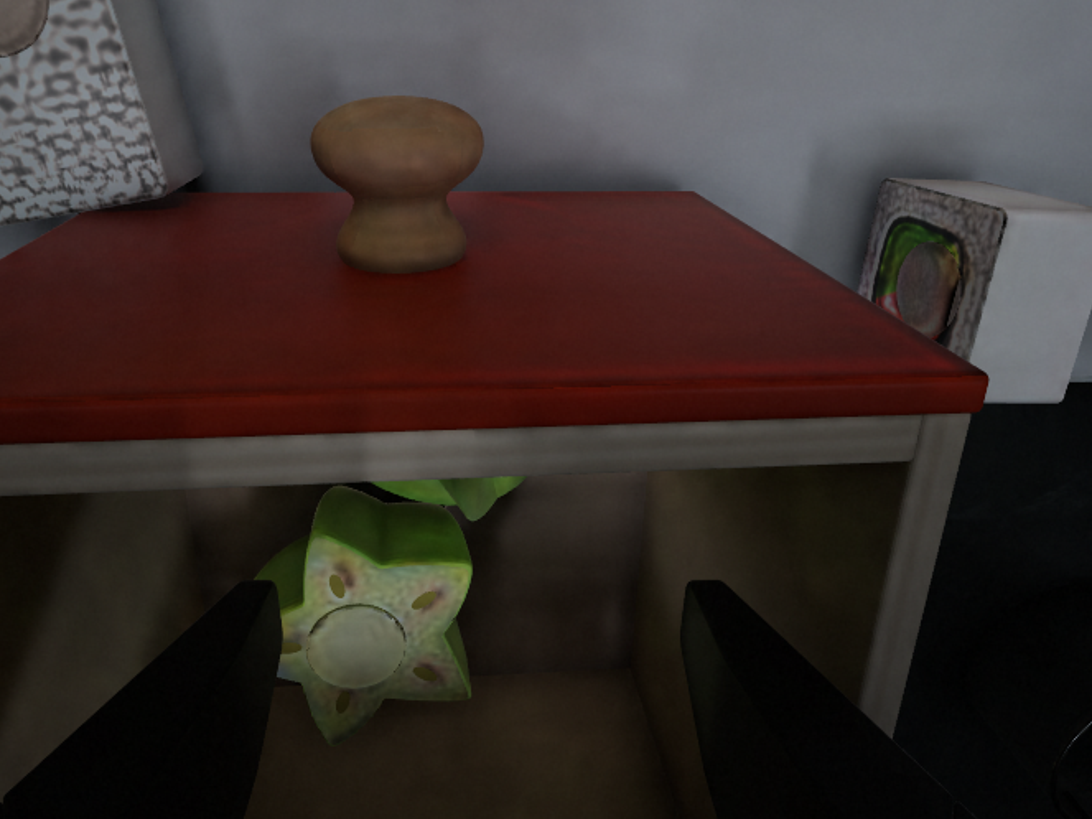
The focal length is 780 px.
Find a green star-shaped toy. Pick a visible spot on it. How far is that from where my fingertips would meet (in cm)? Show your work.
Where the fingertips would meet: at (481, 613), depth ≈ 9.7 cm
Green star-shaped toy: at (356, 552), depth ≈ 14.5 cm
Ahead = object depth - fingertip depth = 14.5 - 9.7 = 4.8 cm
Right of the fingertips ≈ -2.4 cm
Down from the fingertips ≈ 0.8 cm
Straight-line distance = √(ahead² + right² + down²) = √(4.8² + (-2.4)² + 0.8²) = 5.4 cm
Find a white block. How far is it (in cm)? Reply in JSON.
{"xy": [20, 15], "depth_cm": 12.2}
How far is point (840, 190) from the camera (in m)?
0.166
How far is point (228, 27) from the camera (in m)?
0.145
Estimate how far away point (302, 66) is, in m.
0.149
